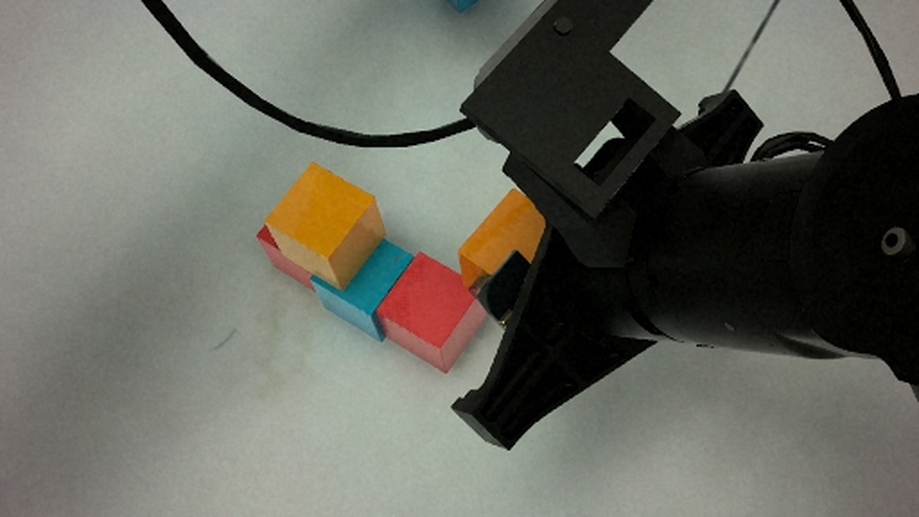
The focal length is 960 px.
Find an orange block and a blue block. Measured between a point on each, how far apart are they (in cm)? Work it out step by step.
Orange block: pixel (329, 232), depth ~ 45.9 cm
Blue block: pixel (356, 298), depth ~ 48.7 cm
Difference in the image plane ~ 3.4 cm
Depth difference = 48.7 - 45.9 = 2.8 cm
Straight-line distance = sqrt(difference in the image plane**2 + depth difference**2) = sqrt(3.4**2 + 2.8**2) = 4.4 cm
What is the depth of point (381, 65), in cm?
59.7
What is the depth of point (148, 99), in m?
0.599
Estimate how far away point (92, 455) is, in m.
0.503
